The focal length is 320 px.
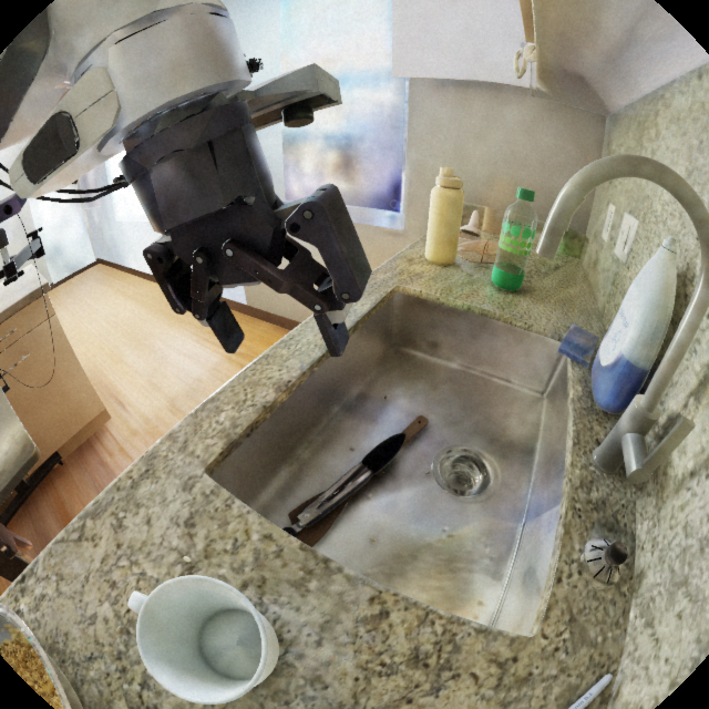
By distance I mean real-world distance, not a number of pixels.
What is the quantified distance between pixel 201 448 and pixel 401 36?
4.371 ft

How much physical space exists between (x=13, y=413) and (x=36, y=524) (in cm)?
115.1

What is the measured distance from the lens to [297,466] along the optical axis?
53.0 cm

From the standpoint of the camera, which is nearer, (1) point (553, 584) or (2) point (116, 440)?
(1) point (553, 584)

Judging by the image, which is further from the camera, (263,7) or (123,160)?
(263,7)

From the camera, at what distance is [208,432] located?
377mm

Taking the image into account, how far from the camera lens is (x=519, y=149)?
91.1 cm

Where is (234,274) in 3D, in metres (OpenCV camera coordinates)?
(-0.071, -0.047, 0.176)

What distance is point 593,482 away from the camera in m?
0.303

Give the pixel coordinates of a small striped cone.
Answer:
(597,566)

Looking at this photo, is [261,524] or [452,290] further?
[452,290]

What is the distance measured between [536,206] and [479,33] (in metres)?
0.686

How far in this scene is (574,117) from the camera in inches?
28.57

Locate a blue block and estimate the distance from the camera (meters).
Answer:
(576,340), 0.516 meters

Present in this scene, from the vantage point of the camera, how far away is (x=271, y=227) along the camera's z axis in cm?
14.6

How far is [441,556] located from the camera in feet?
1.308

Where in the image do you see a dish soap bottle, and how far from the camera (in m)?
(612, 378), 0.361 m

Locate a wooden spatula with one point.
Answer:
[314,533]

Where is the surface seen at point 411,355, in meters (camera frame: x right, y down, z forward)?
(0.141, 0.001, 0.783)

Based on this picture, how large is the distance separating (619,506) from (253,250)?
46.8 cm

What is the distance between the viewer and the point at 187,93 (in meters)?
0.086

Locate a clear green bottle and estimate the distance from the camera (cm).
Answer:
[513,270], 67.0 cm

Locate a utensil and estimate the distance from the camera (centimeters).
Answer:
(335, 491), 46.4 centimeters
